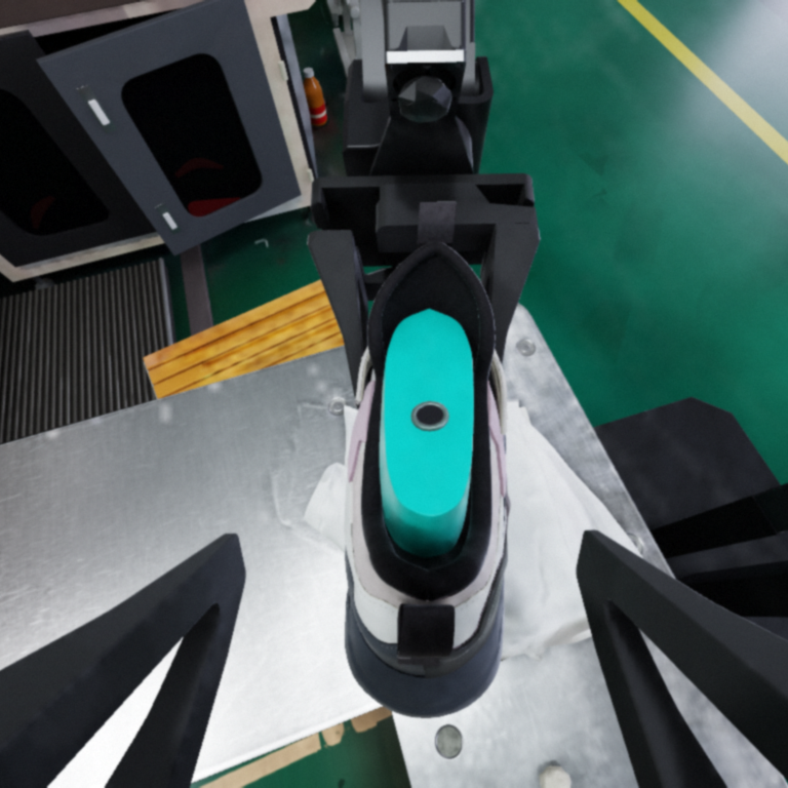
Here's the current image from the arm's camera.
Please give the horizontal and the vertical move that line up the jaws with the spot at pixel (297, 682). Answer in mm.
left 81mm / down 247mm

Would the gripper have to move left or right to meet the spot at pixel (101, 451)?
left

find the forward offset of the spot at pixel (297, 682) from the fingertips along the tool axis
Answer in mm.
125mm

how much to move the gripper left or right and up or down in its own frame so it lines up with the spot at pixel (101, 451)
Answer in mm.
left 274mm / down 139mm

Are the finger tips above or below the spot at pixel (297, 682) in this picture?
above

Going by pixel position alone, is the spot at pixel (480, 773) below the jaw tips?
yes

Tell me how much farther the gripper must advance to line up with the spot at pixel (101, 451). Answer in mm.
265mm

